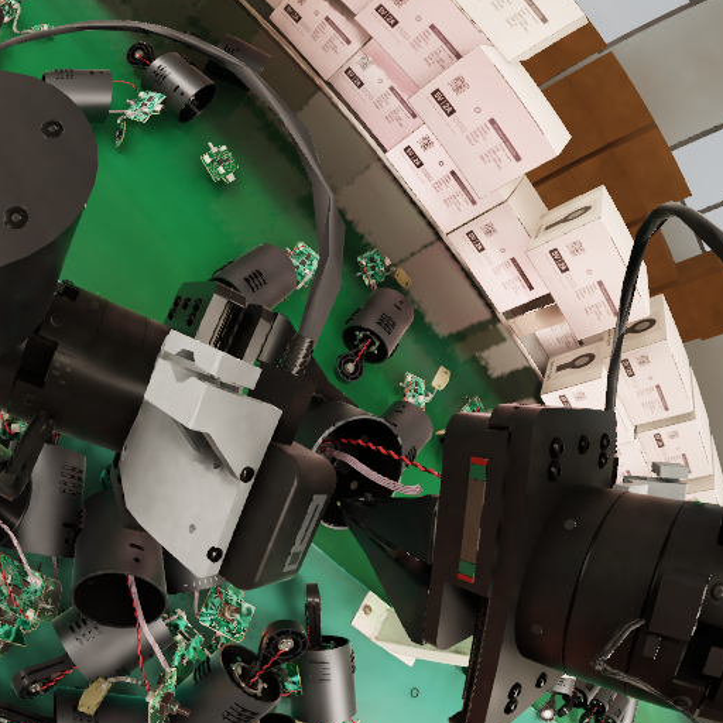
(1) what is distance between pixel (103, 359) and the white carton at (527, 21)
Give it in centimeters.
Solution: ~56.6 cm.
(2) If you stretched a string from pixel (184, 332) straight to pixel (603, 682), how long would it be in centimeters?
Solution: ~18.2 cm.
(3) How far away from the viewer does pixel (603, 682) sit in centimeters?
Solution: ~8.2 cm.
